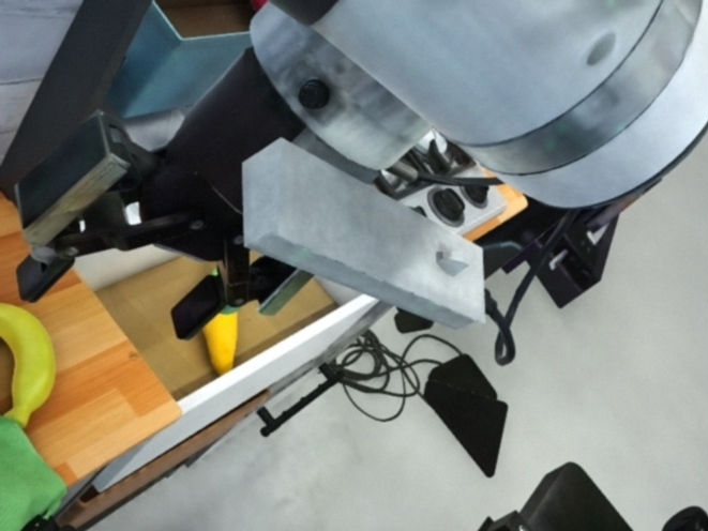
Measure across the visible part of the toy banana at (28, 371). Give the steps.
Physical span: about 7.7 cm
Opposite edges: (26, 310), (30, 414)
Apparent span = sqrt((30 - 26)^2 + (414 - 310)^2) = 104 px
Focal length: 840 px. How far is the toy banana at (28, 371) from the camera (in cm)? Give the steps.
Distance from the camera = focal length * physical span / apparent span = 840 * 7.7 / 104 = 62.2 cm
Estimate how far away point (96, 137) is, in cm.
35.0
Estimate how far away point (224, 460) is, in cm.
136.3
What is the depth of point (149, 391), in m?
0.668
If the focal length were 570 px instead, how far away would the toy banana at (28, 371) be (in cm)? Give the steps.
Distance from the camera = focal length * physical span / apparent span = 570 * 7.7 / 104 = 42.2 cm
